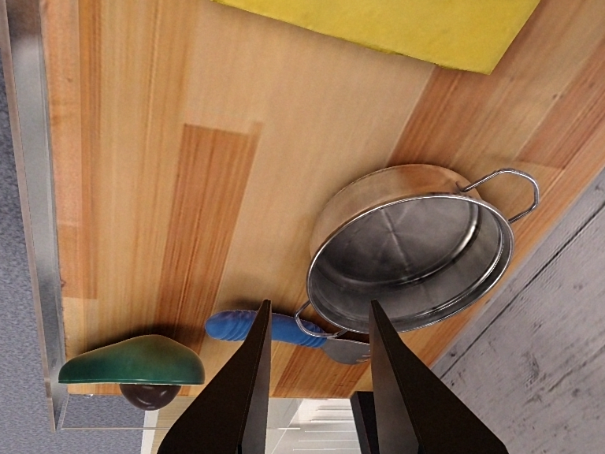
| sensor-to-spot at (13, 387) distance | 1382 mm |
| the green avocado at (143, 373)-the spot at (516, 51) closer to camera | The spot at (516, 51) |
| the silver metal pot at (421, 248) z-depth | 259 mm |
